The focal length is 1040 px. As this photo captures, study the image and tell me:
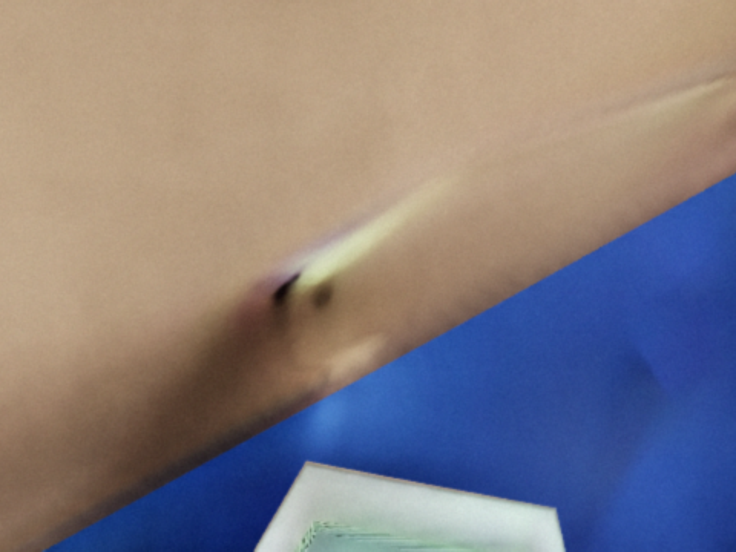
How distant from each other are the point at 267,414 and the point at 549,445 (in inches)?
1.62

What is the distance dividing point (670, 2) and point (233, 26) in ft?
0.171

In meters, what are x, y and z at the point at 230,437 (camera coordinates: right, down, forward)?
(-0.019, 0.023, 0.147)

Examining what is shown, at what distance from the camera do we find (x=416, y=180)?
0.106 m

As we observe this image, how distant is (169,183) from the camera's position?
0.081 metres

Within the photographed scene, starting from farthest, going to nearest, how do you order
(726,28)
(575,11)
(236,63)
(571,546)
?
(571,546) → (726,28) → (575,11) → (236,63)

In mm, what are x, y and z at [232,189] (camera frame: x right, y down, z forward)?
(-11, -7, 87)

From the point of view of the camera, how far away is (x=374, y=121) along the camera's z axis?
9.1 cm

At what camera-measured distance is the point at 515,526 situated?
9.7 cm

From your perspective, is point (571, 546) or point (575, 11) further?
point (571, 546)

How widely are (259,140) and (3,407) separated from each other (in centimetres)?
3.8

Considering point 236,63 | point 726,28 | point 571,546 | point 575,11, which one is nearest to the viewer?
point 236,63

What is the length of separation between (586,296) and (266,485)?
0.183ft

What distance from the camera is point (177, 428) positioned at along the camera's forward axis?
0.131 m

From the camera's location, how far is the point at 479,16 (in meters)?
0.085

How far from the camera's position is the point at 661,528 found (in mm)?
147

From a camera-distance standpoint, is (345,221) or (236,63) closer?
(236,63)

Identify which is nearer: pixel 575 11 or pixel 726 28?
pixel 575 11

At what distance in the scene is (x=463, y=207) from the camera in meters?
0.119

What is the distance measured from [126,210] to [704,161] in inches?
3.91

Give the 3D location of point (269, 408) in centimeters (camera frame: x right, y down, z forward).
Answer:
(-1.4, 1.8, 14.5)

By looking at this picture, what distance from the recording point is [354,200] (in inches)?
4.00

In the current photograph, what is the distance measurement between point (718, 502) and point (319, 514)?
75 millimetres
